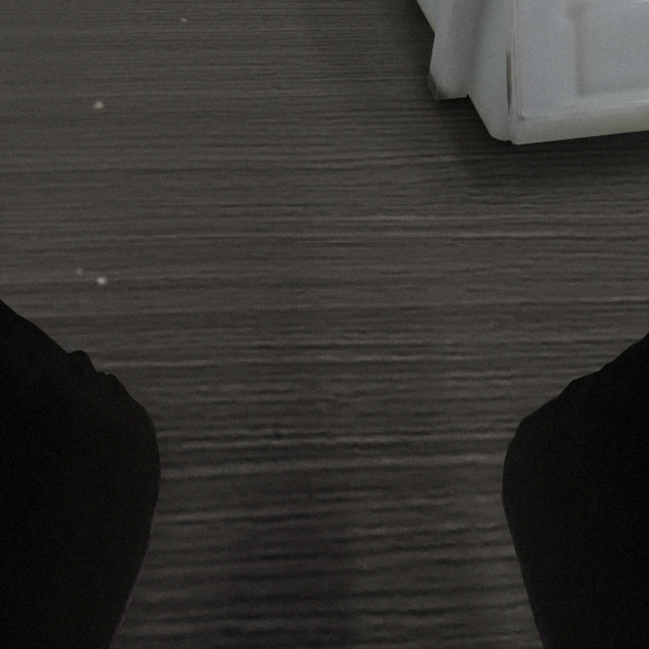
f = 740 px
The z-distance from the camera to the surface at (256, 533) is 14.5cm.
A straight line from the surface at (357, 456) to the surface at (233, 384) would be 3.3cm long.
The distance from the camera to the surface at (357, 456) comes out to 15.6cm.
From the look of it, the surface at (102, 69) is 23.9cm from the camera.
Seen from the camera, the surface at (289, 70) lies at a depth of 24.2cm.
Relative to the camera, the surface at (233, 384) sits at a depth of 16.6cm.
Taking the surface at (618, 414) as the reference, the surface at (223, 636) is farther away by 7.0cm.
